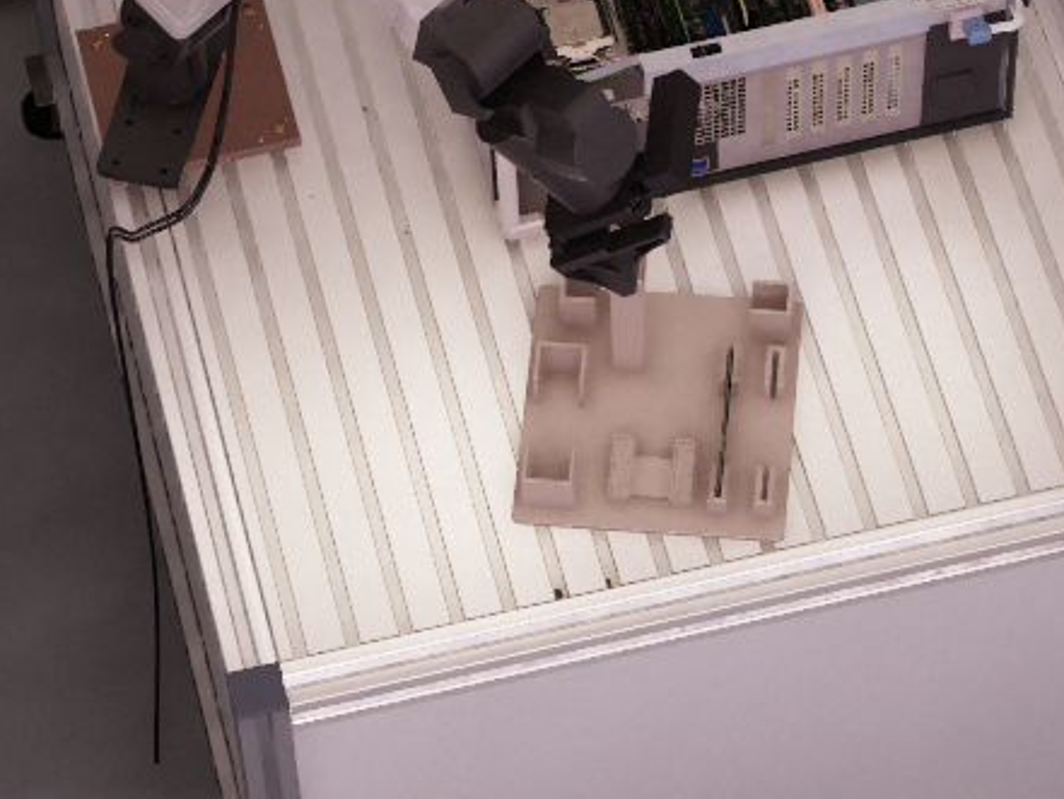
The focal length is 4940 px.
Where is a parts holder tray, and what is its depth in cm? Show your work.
Position in the image: (609, 445)
Opposite edges: (526, 386), (795, 408)
Apparent span = √((795 - 526)² + (408 - 386)²) = 270 px
Real span ≈ 20.8 cm
Distance from the camera = focal length · real span / apparent span = 4940 · 20.8 / 270 = 380.6 cm
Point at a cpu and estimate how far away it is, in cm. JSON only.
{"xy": [580, 25], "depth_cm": 395.9}
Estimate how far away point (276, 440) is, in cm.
378.9
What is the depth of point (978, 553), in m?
3.723
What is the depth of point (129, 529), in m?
4.713
